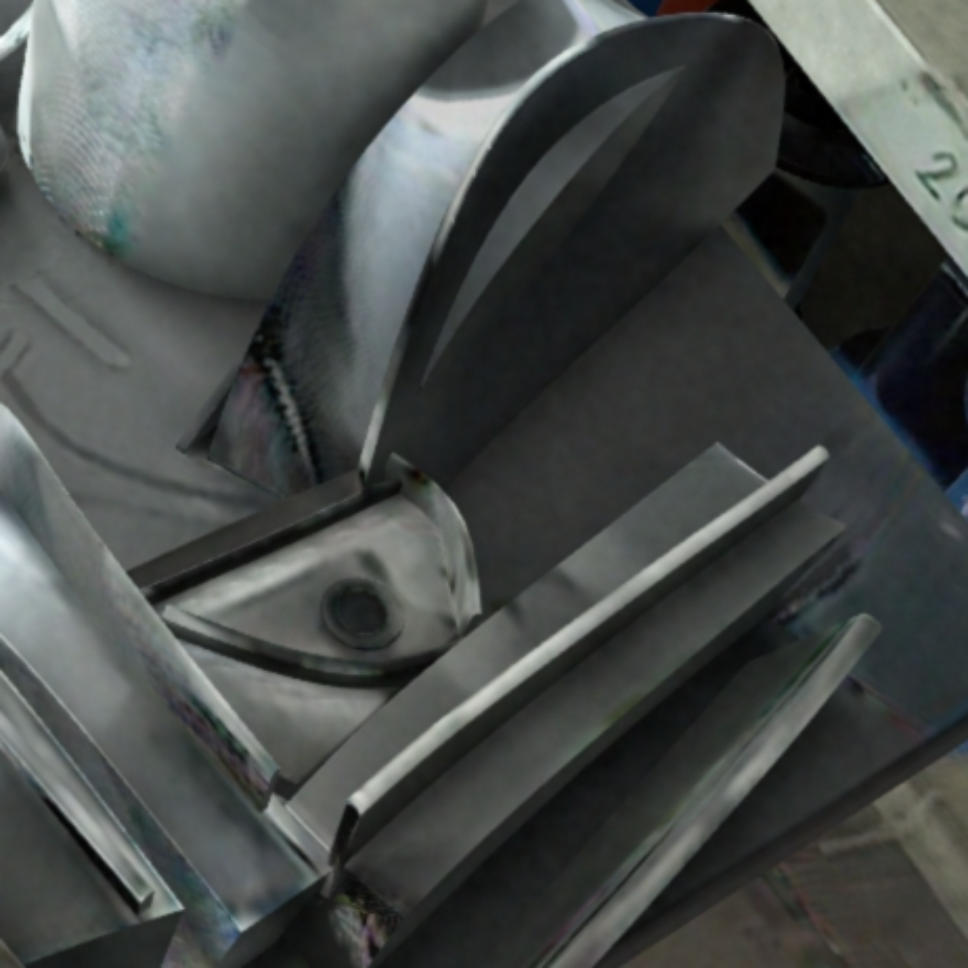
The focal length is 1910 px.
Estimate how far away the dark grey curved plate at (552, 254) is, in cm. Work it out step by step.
Actual size ≈ 15.1 cm
Edge pixels: (245, 479), (712, 12)
Size in the image = √((712 − 245)² + (479 − 12)²) = 660 px
Depth = focal length × actual size / size in the image = 1910 × 15.1 / 660 = 43.7 cm
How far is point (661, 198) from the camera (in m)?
0.475
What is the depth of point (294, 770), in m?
0.370
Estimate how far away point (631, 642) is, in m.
0.389
